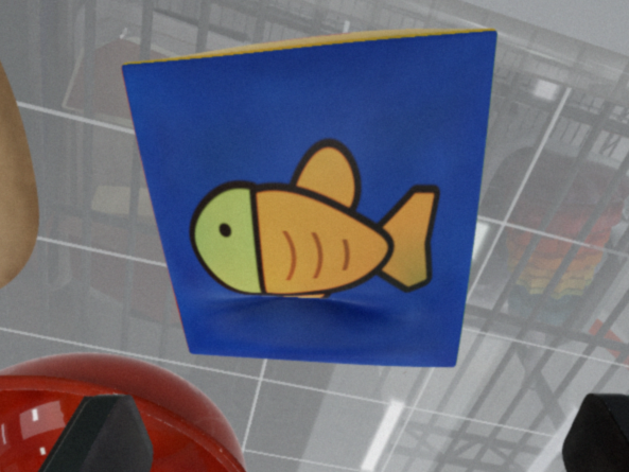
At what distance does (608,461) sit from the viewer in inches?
2.71

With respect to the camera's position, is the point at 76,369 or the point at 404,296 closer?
the point at 404,296

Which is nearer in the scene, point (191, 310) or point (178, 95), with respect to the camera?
point (178, 95)

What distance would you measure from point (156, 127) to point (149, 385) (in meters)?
0.126

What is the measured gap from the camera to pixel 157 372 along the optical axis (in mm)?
192

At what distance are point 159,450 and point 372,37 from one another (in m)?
0.256

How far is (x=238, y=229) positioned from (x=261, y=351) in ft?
0.133

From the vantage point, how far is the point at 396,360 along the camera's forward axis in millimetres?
113

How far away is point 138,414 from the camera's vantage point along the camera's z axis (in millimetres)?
84

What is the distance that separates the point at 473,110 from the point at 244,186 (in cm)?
5.2

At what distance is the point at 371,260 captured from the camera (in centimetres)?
9.4

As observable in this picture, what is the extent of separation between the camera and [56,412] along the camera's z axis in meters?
0.239

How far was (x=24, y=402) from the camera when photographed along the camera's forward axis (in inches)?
8.94

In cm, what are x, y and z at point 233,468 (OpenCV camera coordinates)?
(-3.3, 9.7, 17.8)

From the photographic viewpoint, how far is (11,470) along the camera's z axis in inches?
9.29

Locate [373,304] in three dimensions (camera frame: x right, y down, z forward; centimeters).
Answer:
(1.5, 1.7, 10.5)

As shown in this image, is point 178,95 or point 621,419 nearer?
point 621,419
